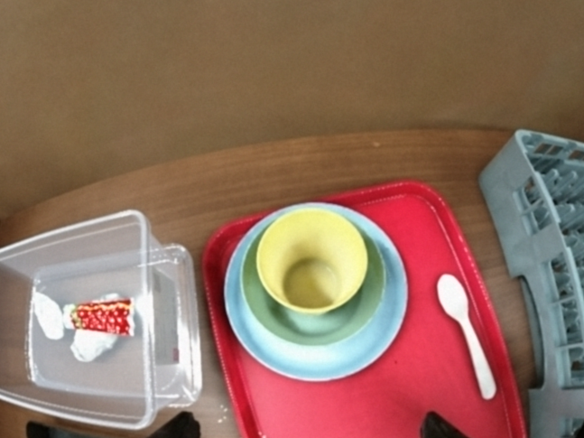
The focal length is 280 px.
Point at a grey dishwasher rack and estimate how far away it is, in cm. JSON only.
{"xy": [511, 199], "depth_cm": 29.1}
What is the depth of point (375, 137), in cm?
38.6
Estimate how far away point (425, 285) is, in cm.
29.3
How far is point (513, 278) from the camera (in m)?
0.301
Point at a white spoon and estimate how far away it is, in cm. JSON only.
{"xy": [446, 291], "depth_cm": 28.6}
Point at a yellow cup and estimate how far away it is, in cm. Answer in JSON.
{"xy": [293, 250], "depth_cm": 24.4}
